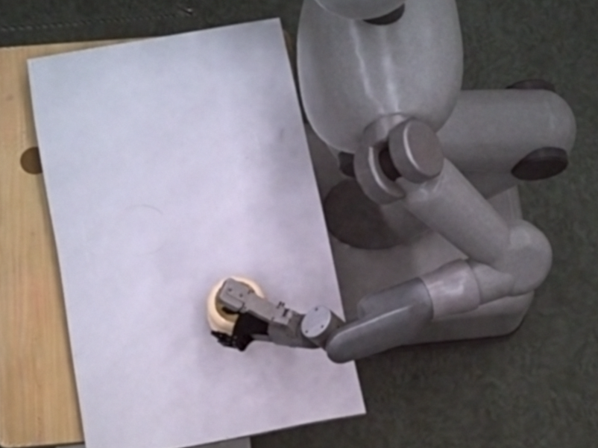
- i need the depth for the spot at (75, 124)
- approximately 2.91 metres
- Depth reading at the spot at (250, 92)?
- approximately 2.94 metres
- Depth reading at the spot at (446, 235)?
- approximately 2.48 metres
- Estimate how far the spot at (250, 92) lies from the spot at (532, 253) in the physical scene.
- approximately 0.70 metres
